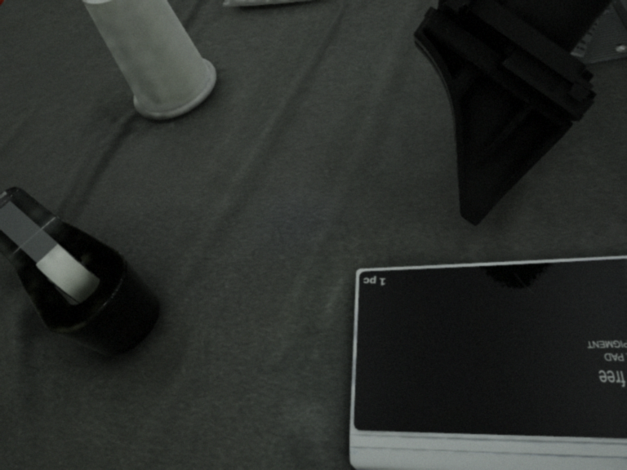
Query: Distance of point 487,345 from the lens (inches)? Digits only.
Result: 11.4
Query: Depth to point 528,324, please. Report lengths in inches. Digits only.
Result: 11.4
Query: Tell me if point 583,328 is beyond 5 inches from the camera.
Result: Yes
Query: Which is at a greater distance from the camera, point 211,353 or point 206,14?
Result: point 206,14
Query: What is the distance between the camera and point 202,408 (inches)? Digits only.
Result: 12.8
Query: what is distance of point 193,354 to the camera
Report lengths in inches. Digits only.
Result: 13.8
